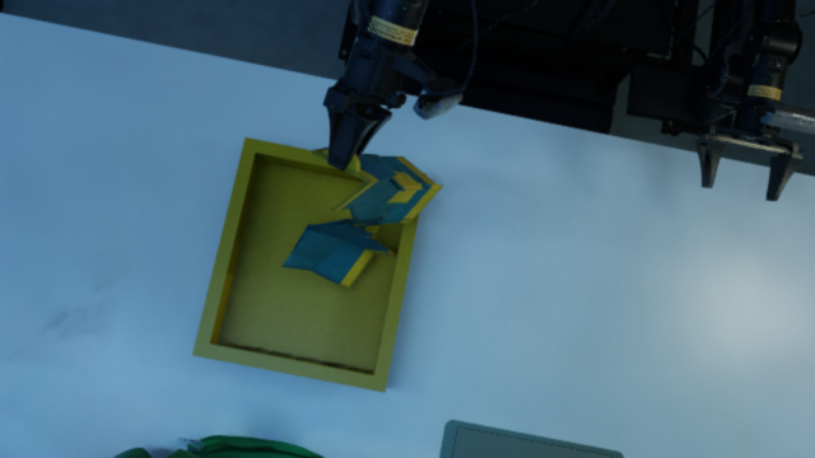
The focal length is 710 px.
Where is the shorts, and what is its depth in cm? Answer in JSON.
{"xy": [387, 185], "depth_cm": 87.5}
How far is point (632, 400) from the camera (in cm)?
118.1
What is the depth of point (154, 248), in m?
1.175
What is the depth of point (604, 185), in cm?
124.1
